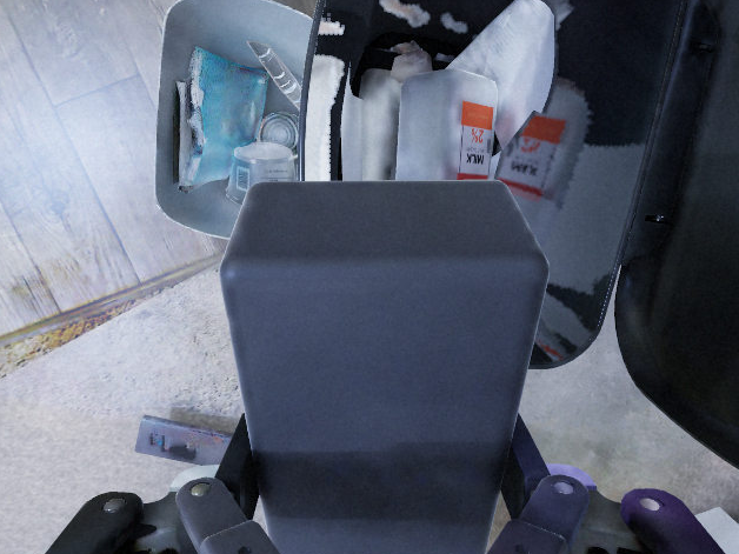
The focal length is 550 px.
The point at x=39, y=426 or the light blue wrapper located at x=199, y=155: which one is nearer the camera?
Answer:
Closer: the light blue wrapper located at x=199, y=155
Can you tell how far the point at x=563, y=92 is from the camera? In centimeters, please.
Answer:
It's roughly 55.2 cm from the lens.
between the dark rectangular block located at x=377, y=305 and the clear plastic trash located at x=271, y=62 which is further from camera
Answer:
The clear plastic trash, I'd say.
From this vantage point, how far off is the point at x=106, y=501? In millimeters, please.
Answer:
It's roughly 129 mm from the lens.
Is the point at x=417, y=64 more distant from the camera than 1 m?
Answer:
no
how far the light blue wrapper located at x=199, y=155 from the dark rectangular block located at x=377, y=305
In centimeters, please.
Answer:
That's roughly 67.3 cm.
